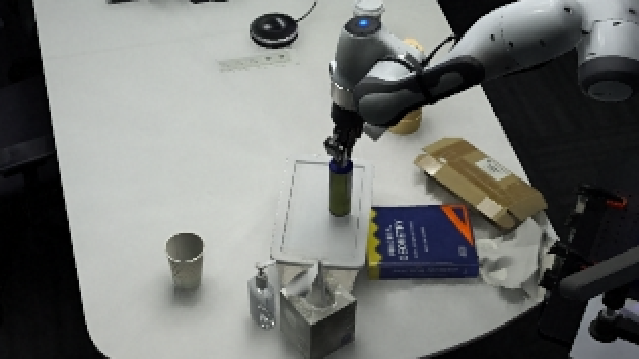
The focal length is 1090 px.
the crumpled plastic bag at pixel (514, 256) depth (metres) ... 2.45
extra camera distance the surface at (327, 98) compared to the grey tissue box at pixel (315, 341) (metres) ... 0.67
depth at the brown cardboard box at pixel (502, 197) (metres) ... 2.52
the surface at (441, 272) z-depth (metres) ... 2.41
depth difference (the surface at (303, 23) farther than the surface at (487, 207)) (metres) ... 0.61
